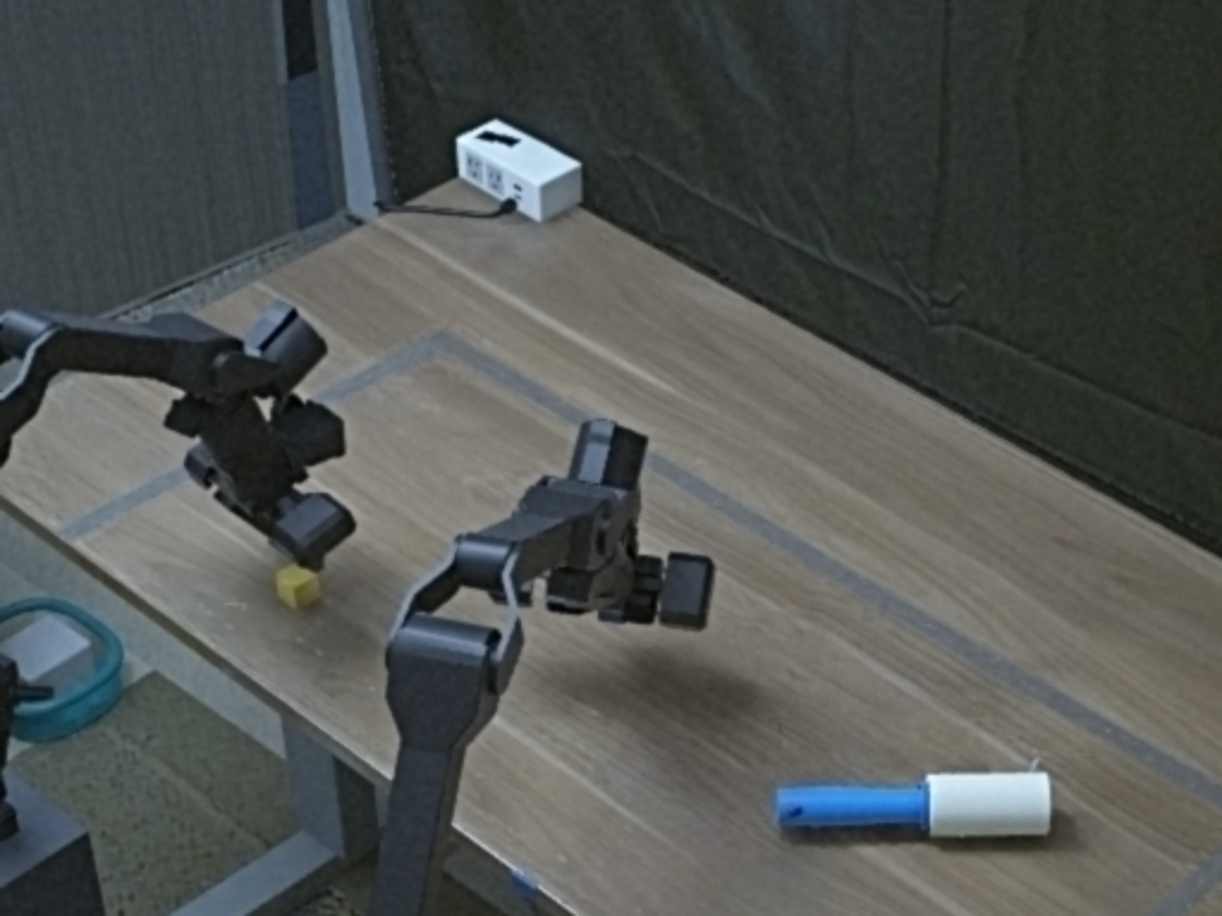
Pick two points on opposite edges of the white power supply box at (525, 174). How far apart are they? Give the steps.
True size ~ 14.8 cm
Opposite edges: (459, 138), (578, 203)
Size in pixels = sqrt((578 - 459)**2 + (203 - 138)**2) = 136 px
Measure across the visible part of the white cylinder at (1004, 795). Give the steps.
True size ~ 9.5 cm
Opposite edges: (933, 797), (1049, 795)
Size in pixels = sqrt((1049 - 933)**2 + (797 - 795)**2) = 116 px
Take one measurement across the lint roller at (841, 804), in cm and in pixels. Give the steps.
True size ~ 12.5 cm
Opposite edges: (777, 804), (932, 804)
Size in pixels = 932 - 777 = 155 px
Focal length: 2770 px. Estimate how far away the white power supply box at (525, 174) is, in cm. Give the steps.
Depth = focal length * true size / size in pixels = 2770 * 14.8 / 136 = 301.4 cm
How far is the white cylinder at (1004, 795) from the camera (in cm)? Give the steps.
Depth = focal length * true size / size in pixels = 2770 * 9.5 / 116 = 226.9 cm
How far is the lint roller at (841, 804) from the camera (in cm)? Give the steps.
Depth = focal length * true size / size in pixels = 2770 * 12.5 / 155 = 223.4 cm
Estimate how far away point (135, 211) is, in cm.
404.9
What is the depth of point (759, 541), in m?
2.55
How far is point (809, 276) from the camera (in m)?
2.79
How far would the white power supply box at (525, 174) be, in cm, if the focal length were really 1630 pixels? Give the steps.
Depth = focal length * true size / size in pixels = 1630 * 14.8 / 136 = 177.4 cm
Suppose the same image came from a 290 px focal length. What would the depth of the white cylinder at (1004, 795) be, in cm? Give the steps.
Depth = focal length * true size / size in pixels = 290 * 9.5 / 116 = 23.8 cm
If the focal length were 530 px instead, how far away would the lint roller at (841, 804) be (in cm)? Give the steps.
Depth = focal length * true size / size in pixels = 530 * 12.5 / 155 = 42.7 cm
